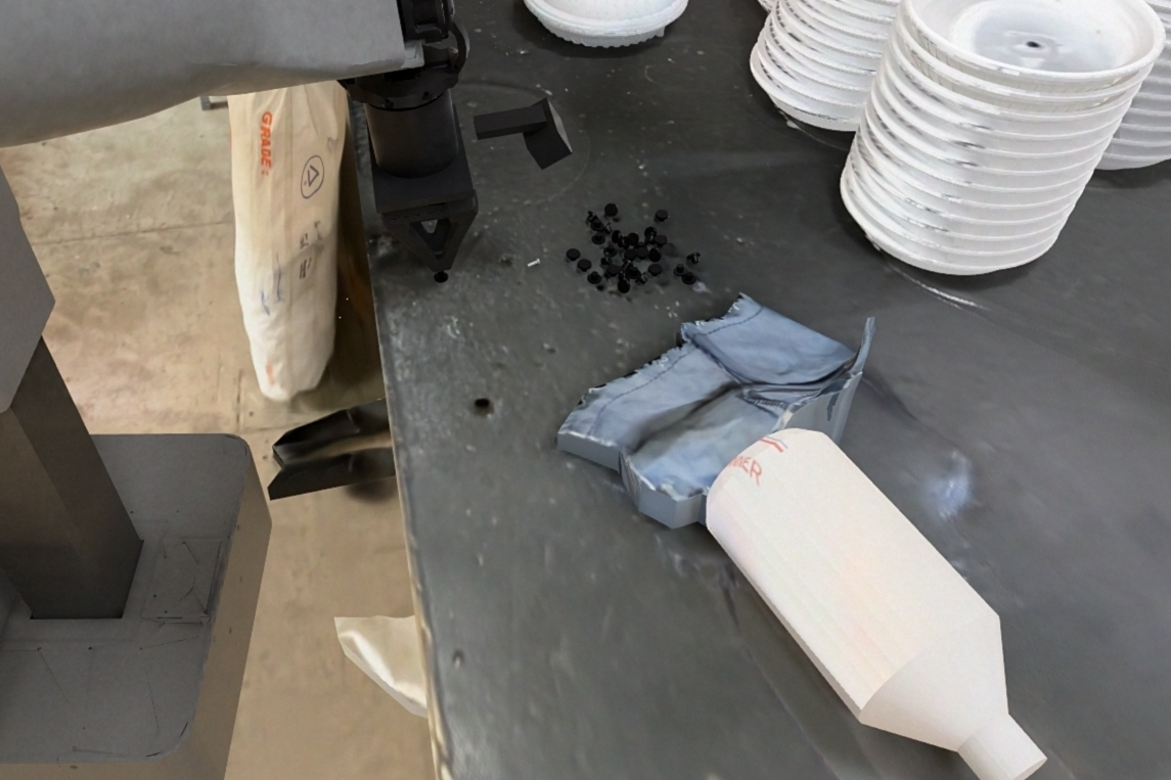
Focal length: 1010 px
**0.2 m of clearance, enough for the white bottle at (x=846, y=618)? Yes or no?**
yes

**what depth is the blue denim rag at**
around 0.707 m

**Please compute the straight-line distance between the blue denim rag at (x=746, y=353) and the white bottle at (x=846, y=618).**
around 0.242 m

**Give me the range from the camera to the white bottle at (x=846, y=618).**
around 0.500 m

